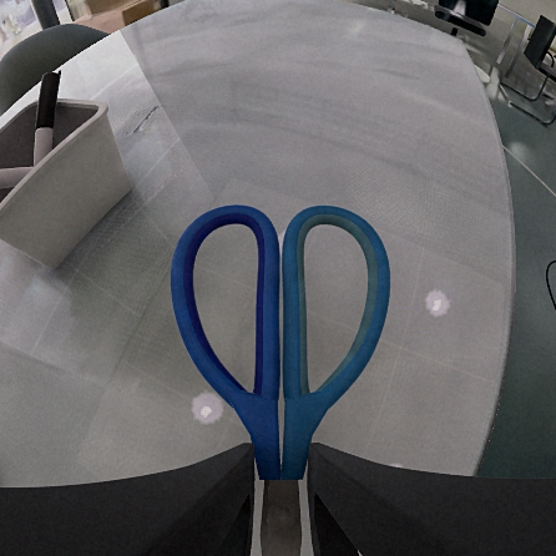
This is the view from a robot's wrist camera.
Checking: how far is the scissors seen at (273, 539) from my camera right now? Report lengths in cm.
5.6

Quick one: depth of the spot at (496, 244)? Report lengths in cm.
17.7

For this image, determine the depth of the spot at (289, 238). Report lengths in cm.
9.1

